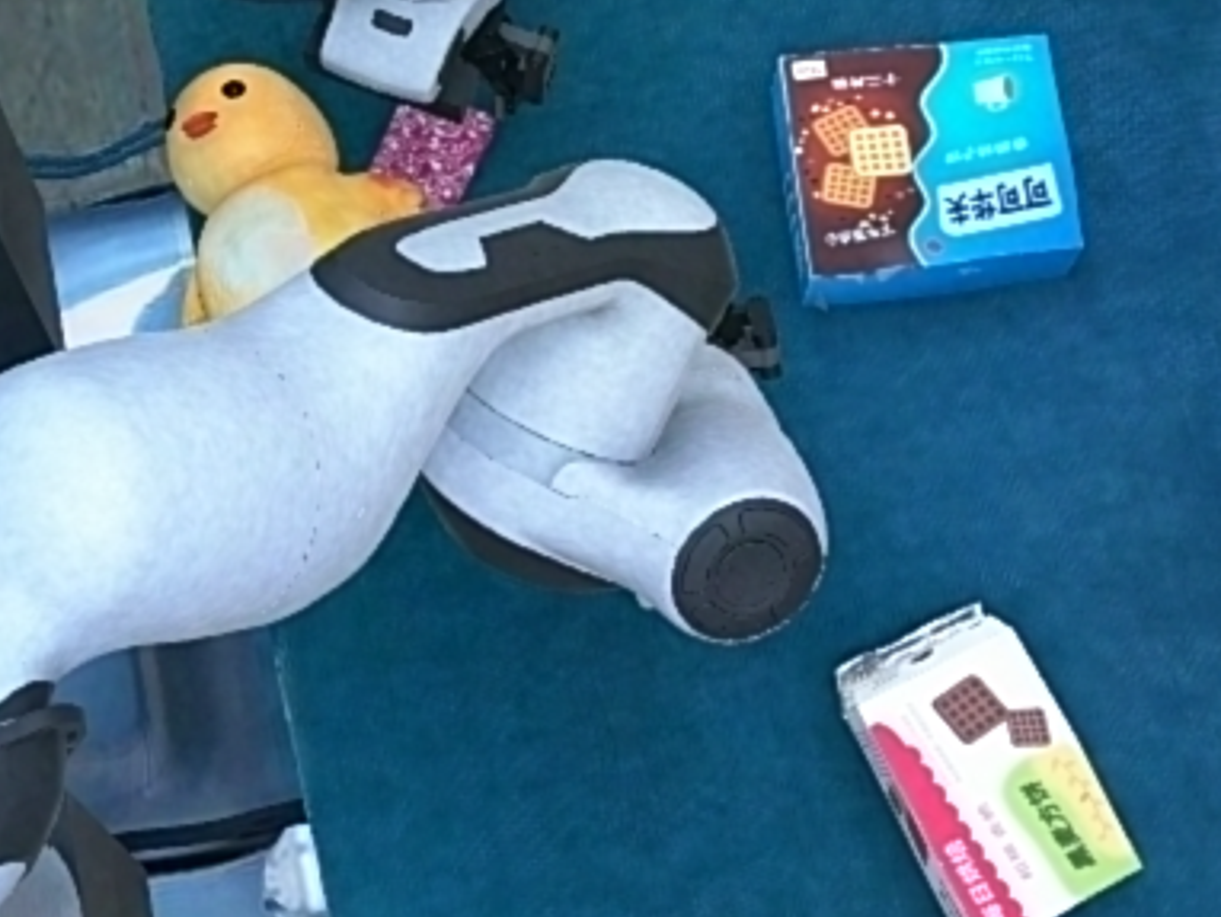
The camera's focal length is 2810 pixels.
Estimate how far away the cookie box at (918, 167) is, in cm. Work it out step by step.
True span ≈ 17.1 cm
Edges: (783, 186), (1067, 148)
Span in pixels = √((1067 - 783)² + (186 - 148)²) = 287 px
Distance from the camera = focal length · true span / span in pixels = 2810 · 17.1 / 287 = 167.4 cm
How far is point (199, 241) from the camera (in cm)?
161.5
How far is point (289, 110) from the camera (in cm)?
162.0
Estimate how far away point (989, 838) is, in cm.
153.7
